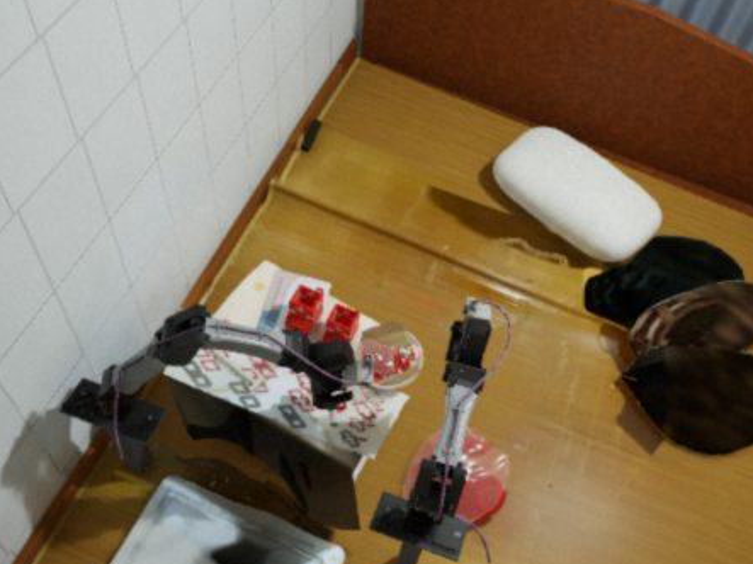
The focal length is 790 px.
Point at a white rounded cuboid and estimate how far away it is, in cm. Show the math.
Pixel: (563, 187)
Opposite edges: (513, 144), (642, 244)
Size in the image = sqrt((642 - 513)^2 + (244 - 144)^2) = 163 px
Real size: about 59.3 cm
Depth = focal length * real size / size in the image = 790 * 59.3 / 163 = 287.4 cm
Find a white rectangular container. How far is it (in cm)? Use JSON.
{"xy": [187, 559], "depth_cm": 208.4}
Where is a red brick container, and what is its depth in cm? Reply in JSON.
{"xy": [303, 310], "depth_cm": 208.4}
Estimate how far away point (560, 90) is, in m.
3.039
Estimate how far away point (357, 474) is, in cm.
228.7
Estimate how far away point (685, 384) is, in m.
2.507
